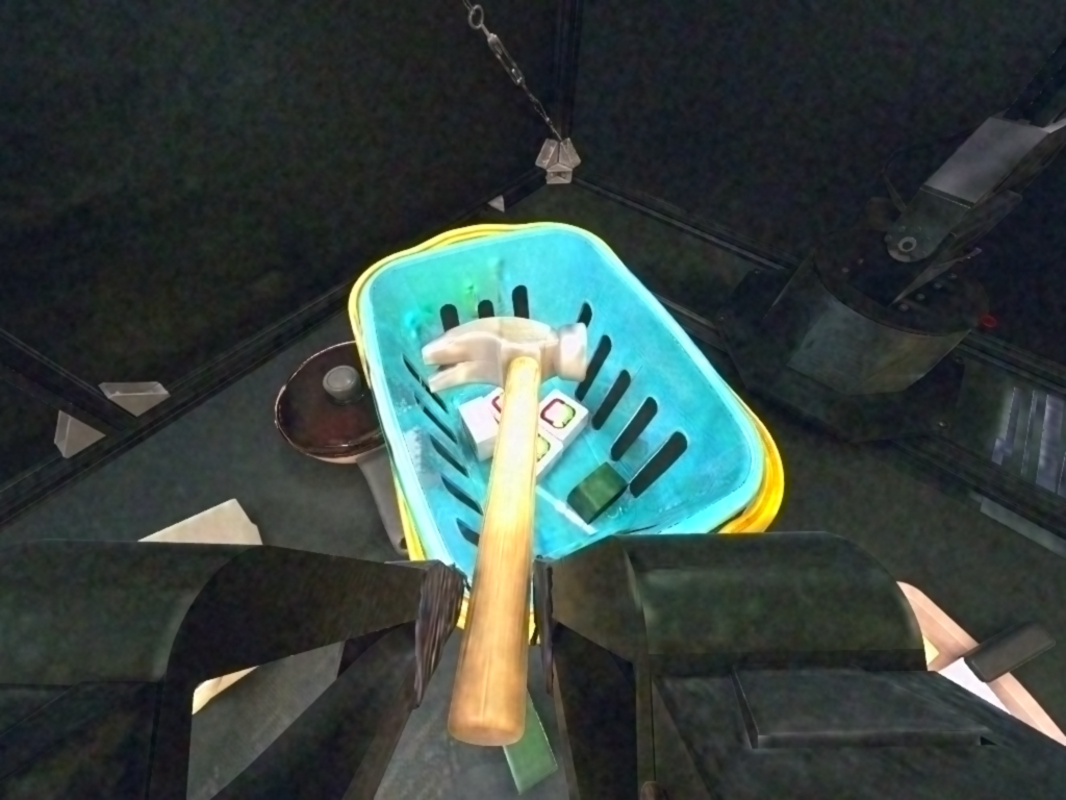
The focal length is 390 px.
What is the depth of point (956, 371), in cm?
35.4
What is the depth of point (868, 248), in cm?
33.0
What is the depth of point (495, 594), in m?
0.088
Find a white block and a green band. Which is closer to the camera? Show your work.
White block: pixel (552, 411), depth ≈ 33.2 cm
Green band: pixel (608, 489), depth ≈ 29.0 cm
Comparison: 29.0 < 33.2
Answer: green band
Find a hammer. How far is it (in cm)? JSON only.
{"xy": [502, 352], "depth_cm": 16.8}
